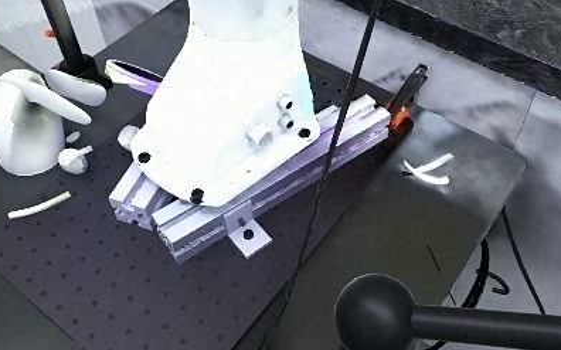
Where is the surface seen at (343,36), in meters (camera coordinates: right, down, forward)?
(0.094, -0.206, 0.867)

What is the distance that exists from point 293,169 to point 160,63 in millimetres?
320

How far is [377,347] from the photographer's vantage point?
0.26m

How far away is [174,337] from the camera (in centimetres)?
59.6

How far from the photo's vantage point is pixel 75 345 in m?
0.61

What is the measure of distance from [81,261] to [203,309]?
0.485 ft

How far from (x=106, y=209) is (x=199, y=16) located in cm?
26.2

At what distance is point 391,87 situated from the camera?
0.87 meters

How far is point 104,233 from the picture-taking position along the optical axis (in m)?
0.67

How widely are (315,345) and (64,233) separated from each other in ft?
0.99

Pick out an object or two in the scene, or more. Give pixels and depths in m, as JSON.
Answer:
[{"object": "ring", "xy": [143, 80], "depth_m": 0.692}]

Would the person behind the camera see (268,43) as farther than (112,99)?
No

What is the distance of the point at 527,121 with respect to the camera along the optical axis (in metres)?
0.75

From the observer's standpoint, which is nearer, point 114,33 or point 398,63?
point 398,63

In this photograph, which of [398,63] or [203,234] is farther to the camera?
[398,63]

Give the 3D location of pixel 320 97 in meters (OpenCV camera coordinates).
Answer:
(0.054, -0.105, 0.792)

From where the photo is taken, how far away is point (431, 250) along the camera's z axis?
2.170 feet

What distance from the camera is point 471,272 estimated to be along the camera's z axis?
3.458 feet
